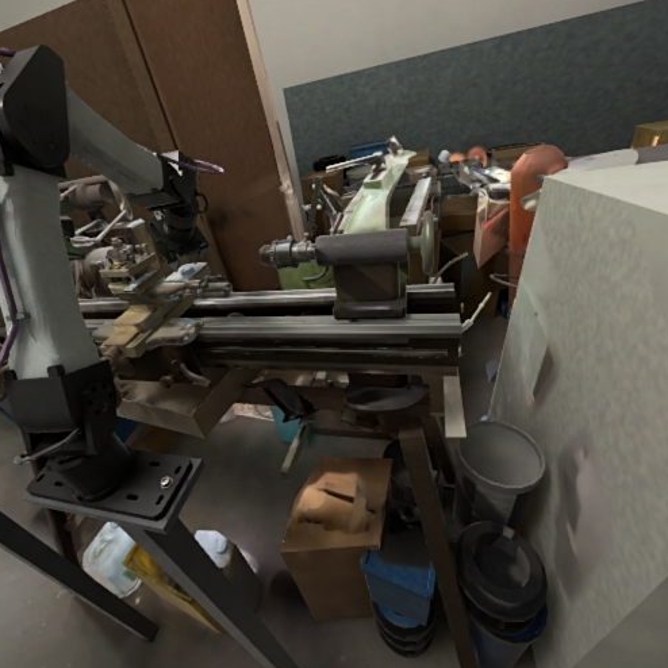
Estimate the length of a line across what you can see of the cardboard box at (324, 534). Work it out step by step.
True size ≈ 24.5 cm
Endpoints: (286, 528), (379, 543)
Size in the image = √((379 − 286)² + (543 − 528)²) = 94 px
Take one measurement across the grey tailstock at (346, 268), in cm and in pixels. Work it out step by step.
True size ≈ 14.7 cm
Endpoints: (346, 234), (347, 320)
Size in the image = √((347 − 346)² + (320 − 234)²) = 86 px
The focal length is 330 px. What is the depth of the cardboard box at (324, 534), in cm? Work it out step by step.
Depth = focal length × true size / size in the image = 330 × 24.5 / 94 = 86.0 cm
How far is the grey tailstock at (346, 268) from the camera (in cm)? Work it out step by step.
Depth = focal length × true size / size in the image = 330 × 14.7 / 86 = 56.4 cm
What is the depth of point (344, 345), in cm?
60.7
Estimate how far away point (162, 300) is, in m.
0.651
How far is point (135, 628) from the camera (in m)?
1.098
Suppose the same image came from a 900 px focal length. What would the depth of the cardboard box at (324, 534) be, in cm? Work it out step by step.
Depth = focal length × true size / size in the image = 900 × 24.5 / 94 = 234.6 cm
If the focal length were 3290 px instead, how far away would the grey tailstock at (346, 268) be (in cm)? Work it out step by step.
Depth = focal length × true size / size in the image = 3290 × 14.7 / 86 = 562.4 cm
